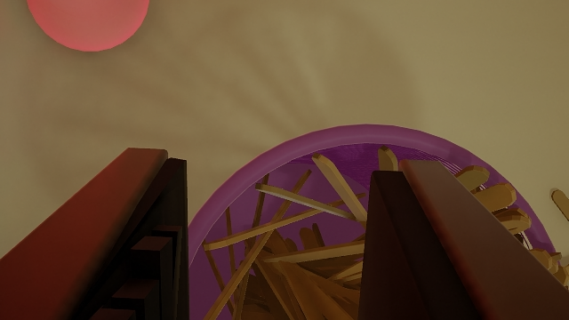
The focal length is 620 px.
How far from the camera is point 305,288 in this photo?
184 mm

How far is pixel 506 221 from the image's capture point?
13.1cm

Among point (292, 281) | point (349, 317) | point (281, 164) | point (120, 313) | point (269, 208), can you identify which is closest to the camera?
point (120, 313)

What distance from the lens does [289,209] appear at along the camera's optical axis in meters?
0.220

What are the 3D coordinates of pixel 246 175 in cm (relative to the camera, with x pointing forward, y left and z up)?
(12.5, 0.8, -0.3)

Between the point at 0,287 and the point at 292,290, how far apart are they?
150 mm

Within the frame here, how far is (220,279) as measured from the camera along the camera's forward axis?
19.0 cm

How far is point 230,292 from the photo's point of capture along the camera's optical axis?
14.3 centimetres

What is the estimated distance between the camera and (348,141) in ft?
0.424

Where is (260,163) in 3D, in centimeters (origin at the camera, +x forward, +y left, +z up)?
(12.5, 0.5, -0.1)

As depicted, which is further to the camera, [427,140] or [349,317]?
[349,317]

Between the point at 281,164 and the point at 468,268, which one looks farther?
the point at 281,164

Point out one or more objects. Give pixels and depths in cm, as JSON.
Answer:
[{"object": "tan wooden stick", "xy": [560, 204], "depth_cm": 23.7}, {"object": "wooden stirrer", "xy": [345, 214], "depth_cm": 17.0}]

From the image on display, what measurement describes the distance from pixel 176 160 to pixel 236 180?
2.52 inches

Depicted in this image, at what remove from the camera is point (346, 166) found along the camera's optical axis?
0.677 ft

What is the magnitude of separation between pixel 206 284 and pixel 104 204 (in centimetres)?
17.1

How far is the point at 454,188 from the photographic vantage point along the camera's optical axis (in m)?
0.055

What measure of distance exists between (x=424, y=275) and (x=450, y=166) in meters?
0.106
